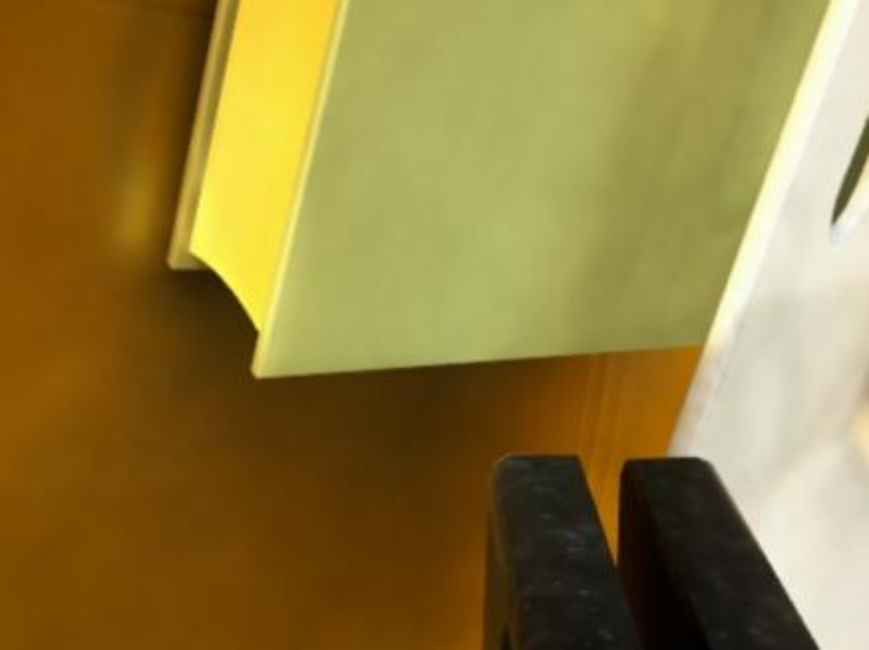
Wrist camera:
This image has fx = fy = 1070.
the surface at (305,259) position wrt fingertips ... Left: 0.032 meters; up: 0.003 meters; forward: 0.094 meters.
sideways alignment to the surface at (696,273) ... Right: 0.051 meters.
